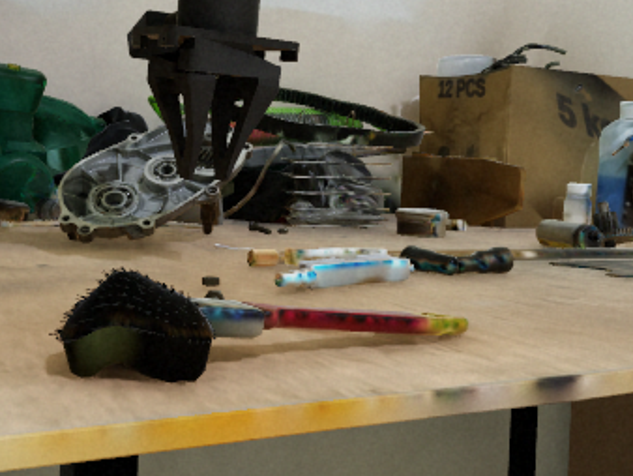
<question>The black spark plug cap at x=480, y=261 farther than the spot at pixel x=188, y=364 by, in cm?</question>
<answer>~32.9 centimeters</answer>
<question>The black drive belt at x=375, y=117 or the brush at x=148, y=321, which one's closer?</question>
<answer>the brush</answer>
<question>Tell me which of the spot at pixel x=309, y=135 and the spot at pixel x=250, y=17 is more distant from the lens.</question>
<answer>the spot at pixel x=309, y=135</answer>
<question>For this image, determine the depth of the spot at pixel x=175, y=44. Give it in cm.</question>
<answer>~48.9 centimeters</answer>
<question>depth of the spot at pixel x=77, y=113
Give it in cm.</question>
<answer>~96.0 centimeters</answer>
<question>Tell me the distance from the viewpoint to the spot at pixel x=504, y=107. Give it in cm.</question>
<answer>~111.1 centimeters</answer>
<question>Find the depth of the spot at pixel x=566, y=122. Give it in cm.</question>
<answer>~115.7 centimeters</answer>
